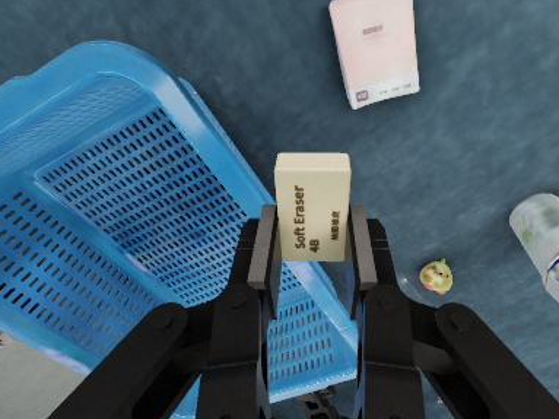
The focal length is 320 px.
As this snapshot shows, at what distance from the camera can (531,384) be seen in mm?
67

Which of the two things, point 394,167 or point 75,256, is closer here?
point 394,167

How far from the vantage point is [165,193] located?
335 mm

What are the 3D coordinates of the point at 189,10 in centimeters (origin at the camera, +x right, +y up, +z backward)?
(-6.4, 14.3, -24.3)

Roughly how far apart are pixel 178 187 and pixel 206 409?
0.28 meters

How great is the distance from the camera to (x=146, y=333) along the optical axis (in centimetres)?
8.7

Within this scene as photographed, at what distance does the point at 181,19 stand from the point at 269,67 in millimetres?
70

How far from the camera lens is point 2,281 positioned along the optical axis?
11.90 inches

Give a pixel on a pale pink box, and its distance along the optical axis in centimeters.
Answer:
(383, 18), 21.3 centimeters

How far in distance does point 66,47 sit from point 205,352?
277 millimetres

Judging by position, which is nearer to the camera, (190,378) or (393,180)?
(190,378)

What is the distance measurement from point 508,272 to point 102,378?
43.4 cm

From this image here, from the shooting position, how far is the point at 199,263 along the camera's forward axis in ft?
1.28

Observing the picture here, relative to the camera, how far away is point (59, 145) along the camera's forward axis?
306 millimetres

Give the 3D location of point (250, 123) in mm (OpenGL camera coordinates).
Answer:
(-24, 75, -289)

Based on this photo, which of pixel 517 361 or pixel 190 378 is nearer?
pixel 517 361

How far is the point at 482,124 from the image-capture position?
0.27m

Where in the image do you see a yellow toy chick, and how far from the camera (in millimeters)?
(440, 272), 346 millimeters

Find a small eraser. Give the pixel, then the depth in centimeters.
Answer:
(310, 235), 12.0 centimeters

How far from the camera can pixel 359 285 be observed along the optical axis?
94 mm

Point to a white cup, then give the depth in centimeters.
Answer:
[543, 221], 27.8 centimeters

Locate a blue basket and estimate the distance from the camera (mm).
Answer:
(40,110), 184 mm
